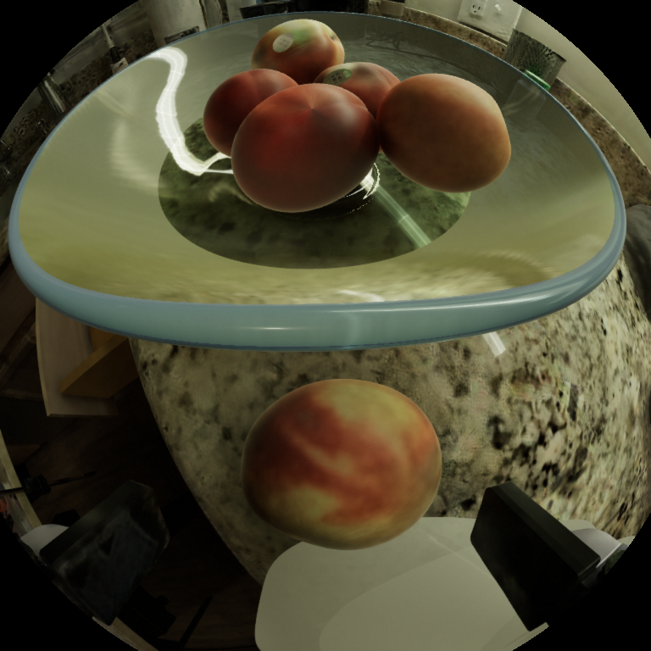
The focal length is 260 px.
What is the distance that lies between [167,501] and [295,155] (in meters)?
1.351

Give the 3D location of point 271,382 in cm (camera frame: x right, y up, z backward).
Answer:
(-2.6, -2.8, -12.1)

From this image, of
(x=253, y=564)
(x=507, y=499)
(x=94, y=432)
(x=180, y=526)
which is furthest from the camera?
(x=94, y=432)

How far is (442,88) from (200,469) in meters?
0.201

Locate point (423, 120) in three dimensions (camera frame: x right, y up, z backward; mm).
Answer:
(36, 76, -70)

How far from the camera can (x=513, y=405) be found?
119 mm

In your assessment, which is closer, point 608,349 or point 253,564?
point 253,564

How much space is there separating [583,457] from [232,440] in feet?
0.800

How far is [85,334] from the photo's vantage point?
284mm

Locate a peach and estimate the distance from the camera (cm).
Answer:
[360, 433], 5.7 cm

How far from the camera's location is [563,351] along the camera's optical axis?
0.420 ft

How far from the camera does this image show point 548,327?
13.2 centimetres

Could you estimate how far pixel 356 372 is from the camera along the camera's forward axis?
12.3cm

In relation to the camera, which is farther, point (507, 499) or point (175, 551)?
point (175, 551)

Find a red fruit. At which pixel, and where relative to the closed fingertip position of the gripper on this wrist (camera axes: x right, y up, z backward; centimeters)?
(275, 164), offset (-1.8, 11.4, -2.4)

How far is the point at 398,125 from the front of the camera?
0.078 meters

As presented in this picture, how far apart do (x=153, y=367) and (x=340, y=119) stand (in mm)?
150

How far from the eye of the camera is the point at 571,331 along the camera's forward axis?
0.434ft

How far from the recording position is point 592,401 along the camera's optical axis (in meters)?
0.117

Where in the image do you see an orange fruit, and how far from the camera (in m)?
[473,143], 0.069 m
